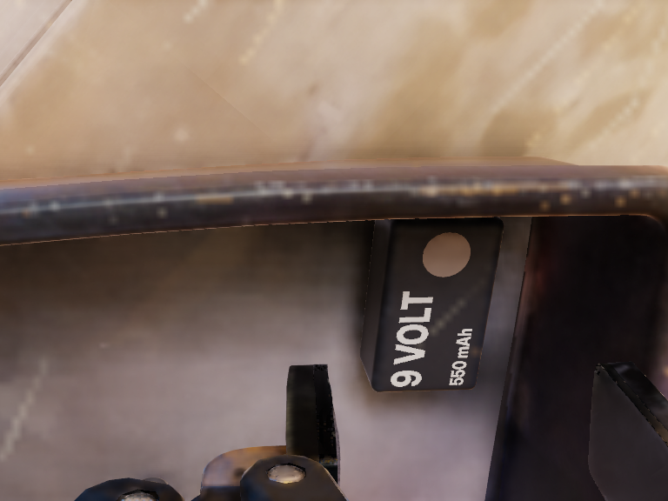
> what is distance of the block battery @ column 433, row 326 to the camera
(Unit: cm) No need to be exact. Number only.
22
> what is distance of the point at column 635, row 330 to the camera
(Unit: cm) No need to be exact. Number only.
20
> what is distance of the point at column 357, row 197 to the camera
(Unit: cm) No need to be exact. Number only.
16
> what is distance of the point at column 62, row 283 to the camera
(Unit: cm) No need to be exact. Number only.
21
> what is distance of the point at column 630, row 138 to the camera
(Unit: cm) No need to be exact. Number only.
23
